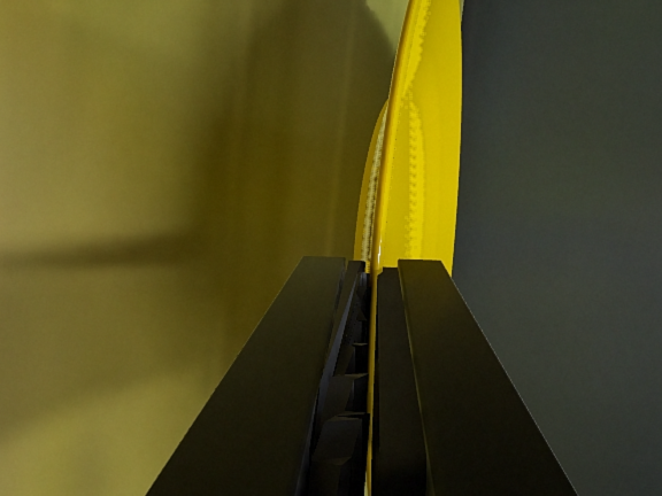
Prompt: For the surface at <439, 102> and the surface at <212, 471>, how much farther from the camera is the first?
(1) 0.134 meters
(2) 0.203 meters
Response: 1

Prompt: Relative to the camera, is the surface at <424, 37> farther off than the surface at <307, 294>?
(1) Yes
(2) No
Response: 1

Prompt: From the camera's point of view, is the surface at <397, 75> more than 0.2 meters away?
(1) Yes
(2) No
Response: 2

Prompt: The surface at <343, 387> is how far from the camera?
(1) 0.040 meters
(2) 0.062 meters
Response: 1

